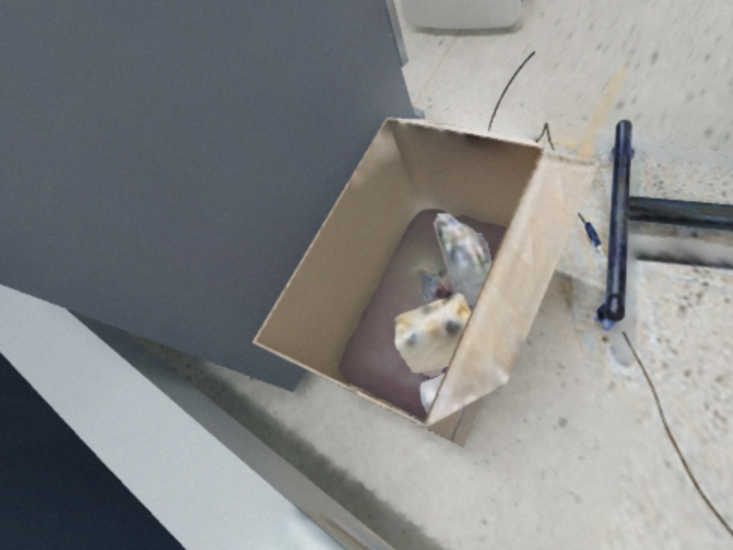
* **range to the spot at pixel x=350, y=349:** 802mm
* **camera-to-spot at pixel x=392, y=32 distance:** 711mm
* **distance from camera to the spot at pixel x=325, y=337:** 764mm
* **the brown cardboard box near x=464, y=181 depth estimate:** 763mm
